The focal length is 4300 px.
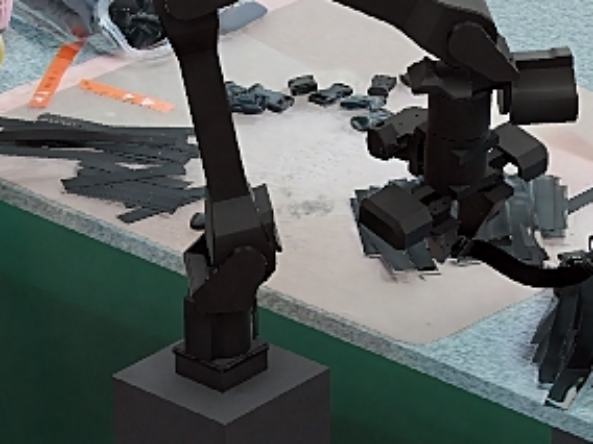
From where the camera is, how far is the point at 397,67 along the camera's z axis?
4.486 meters

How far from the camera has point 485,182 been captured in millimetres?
3850

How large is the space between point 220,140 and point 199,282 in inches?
5.48

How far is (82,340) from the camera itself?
18.140 feet

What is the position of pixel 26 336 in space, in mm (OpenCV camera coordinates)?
(-349, 148, 5541)

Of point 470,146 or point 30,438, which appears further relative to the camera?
point 30,438

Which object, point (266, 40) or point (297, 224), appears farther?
point (266, 40)

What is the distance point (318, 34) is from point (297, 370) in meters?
0.743

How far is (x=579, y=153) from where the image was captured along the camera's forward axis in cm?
429.4

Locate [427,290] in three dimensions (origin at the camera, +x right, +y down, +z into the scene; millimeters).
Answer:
(122, 65, 4030)

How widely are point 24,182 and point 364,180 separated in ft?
1.104

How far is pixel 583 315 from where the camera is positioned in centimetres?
391.5

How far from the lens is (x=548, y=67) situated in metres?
3.793

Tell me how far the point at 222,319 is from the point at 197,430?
101 mm

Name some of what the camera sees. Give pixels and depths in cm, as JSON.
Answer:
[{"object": "black webbing strap", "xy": [105, 178], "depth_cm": 424.3}]

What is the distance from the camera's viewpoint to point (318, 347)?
216.76 inches

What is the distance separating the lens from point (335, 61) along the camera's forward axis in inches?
177.17

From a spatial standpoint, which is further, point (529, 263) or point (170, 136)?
point (170, 136)
